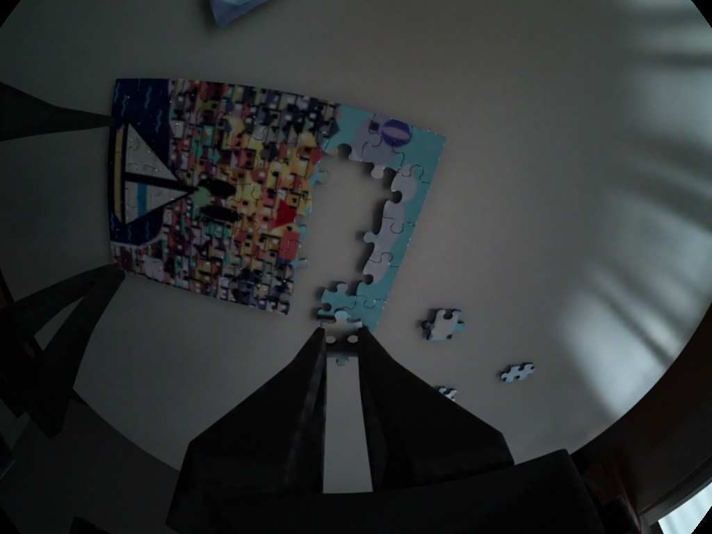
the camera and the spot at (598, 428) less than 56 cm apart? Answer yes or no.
yes
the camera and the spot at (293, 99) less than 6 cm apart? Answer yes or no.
no
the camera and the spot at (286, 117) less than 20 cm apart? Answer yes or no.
yes
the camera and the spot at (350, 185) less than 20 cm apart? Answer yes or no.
yes
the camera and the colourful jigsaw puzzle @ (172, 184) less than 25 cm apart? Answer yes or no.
yes
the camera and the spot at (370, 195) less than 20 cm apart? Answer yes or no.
yes
